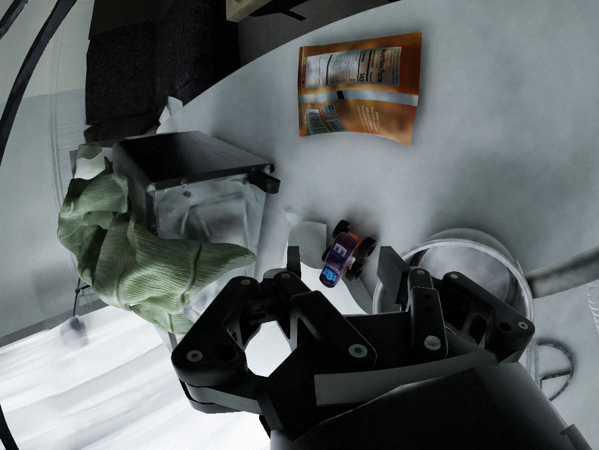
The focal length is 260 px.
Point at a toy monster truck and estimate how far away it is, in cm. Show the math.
Pixel: (336, 266)
Edges: (327, 287), (356, 236)
Size in the image = sqrt((356 - 327)**2 + (287 - 236)**2) = 59 px
Real size ~ 7.4 cm
Depth = focal length * real size / size in the image = 260 * 7.4 / 59 = 32.6 cm
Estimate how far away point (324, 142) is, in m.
0.321
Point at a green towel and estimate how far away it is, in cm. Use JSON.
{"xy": [92, 227], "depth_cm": 29.7}
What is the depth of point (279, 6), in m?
0.359
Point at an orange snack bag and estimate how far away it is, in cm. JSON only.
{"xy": [357, 87], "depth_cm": 23.0}
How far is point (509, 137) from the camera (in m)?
0.179
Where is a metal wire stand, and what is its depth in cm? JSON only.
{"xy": [536, 379], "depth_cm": 14.1}
